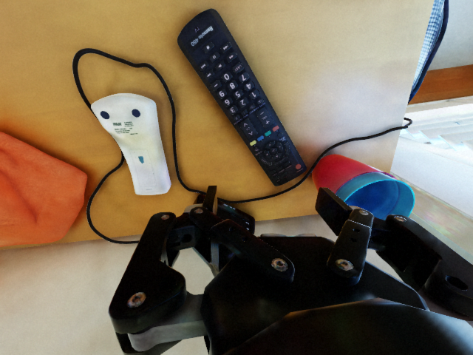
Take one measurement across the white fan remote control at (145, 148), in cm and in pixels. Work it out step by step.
Real size ≈ 12.9 cm
Edge pixels: (117, 93), (167, 191)
Size in pixels = √((167 − 117)² + (191 − 93)²) = 110 px
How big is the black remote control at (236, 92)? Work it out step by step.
Real size ≈ 21.4 cm
Edge pixels: (192, 18), (289, 181)
Size in pixels = √((289 − 192)² + (181 − 18)²) = 190 px
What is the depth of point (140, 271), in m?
0.071
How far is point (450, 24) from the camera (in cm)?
81.6
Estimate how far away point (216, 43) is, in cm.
19.1
